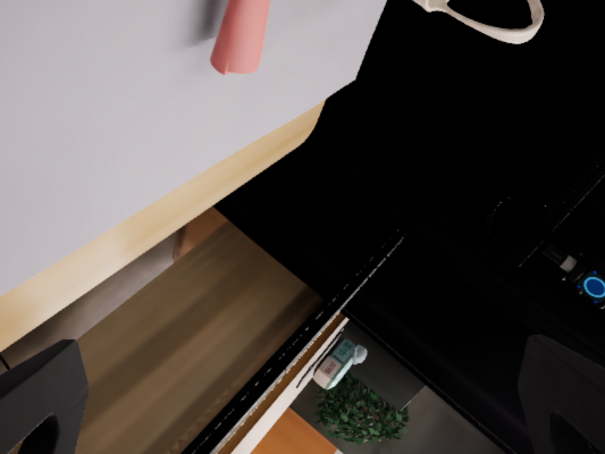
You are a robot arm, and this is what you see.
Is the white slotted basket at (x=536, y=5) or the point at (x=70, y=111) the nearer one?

In the depth comparison of the white slotted basket at (x=536, y=5) and the point at (x=70, y=111), the closer one is the point at (x=70, y=111).

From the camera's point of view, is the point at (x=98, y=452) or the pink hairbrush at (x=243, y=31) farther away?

Between the pink hairbrush at (x=243, y=31) and the point at (x=98, y=452), the one lying at greater depth is the point at (x=98, y=452).

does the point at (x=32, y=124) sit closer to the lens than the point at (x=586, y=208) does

yes

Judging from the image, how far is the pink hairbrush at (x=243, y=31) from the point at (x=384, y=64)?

Between the pink hairbrush at (x=243, y=31) and the point at (x=384, y=64), the distance is 1.45 m.

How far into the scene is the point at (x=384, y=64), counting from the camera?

The point at (x=384, y=64) sits 1.70 m from the camera.

